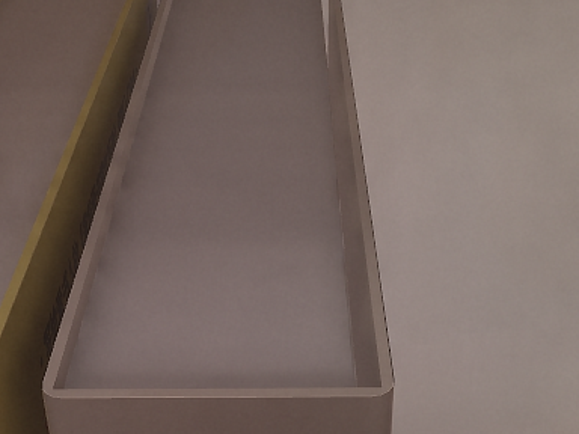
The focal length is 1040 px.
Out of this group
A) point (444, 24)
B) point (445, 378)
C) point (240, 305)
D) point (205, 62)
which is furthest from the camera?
point (445, 378)

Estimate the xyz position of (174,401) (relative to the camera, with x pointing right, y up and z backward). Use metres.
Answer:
(-0.014, -0.022, -0.122)

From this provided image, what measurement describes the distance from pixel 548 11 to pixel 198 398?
0.290 metres

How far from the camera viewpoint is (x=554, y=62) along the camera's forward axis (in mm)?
385

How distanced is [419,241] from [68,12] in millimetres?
225

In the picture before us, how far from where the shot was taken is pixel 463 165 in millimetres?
407

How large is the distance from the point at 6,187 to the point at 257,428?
0.065 m

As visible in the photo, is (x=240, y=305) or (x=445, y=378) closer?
(x=240, y=305)

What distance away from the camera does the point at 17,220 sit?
15.5 cm

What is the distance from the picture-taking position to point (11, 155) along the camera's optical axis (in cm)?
17.4

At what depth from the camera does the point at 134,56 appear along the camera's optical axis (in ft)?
0.763

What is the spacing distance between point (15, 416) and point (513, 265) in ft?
1.069

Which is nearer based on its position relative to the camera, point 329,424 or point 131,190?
point 329,424

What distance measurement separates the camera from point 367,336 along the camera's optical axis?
147mm

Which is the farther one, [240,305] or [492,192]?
[492,192]

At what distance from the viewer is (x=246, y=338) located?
0.450 ft

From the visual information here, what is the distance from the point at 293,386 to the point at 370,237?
0.103 feet

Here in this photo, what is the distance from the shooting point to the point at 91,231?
0.154 meters

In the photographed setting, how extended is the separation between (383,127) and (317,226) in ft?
0.796

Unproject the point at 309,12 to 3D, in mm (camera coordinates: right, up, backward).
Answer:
(5, 48, -244)

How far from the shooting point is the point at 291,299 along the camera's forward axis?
5.70 inches

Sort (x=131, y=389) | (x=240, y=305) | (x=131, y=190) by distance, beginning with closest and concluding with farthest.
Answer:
(x=131, y=389)
(x=240, y=305)
(x=131, y=190)

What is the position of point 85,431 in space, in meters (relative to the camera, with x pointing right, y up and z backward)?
(-0.025, -0.026, -0.125)
